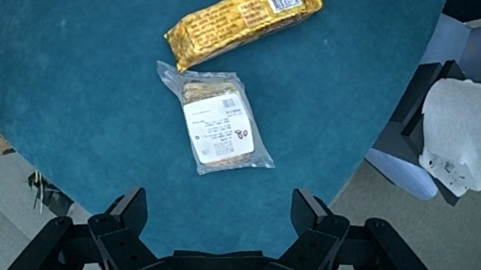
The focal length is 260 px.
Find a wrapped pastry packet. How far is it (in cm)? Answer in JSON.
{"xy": [223, 123], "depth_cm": 27.7}
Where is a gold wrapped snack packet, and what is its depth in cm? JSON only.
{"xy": [216, 20], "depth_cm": 26.4}
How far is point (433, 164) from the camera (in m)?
0.318
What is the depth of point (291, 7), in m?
0.261
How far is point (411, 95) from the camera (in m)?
0.344
